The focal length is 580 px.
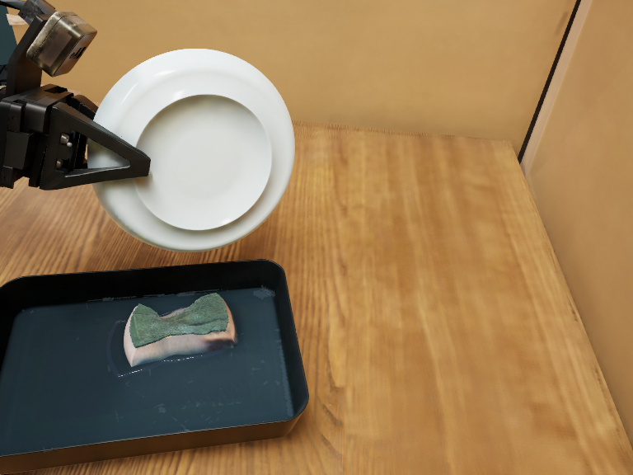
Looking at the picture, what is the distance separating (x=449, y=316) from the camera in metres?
0.61

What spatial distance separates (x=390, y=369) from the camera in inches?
21.70

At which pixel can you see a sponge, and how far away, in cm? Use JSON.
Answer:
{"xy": [218, 323], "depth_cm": 53.9}

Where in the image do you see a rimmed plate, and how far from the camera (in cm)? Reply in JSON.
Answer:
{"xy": [209, 186], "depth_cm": 50.5}

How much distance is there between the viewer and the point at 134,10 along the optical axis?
0.79 metres

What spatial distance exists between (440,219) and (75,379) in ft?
1.49

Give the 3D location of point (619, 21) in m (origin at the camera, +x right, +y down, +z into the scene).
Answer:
(0.311, -0.221, 0.593)

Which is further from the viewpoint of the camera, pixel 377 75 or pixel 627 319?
pixel 377 75

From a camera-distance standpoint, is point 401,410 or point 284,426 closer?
point 284,426

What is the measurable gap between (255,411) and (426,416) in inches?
5.98

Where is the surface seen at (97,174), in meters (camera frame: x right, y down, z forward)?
(-0.170, -0.049, 0.450)

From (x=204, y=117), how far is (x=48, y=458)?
290 mm

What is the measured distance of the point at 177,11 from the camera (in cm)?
78.9

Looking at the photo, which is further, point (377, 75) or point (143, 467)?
point (377, 75)

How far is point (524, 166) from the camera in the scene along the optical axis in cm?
86.3

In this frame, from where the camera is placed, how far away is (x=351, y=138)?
86.0 cm

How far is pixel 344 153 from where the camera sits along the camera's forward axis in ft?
2.72

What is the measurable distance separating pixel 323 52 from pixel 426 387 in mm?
495

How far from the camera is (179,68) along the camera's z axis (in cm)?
45.3
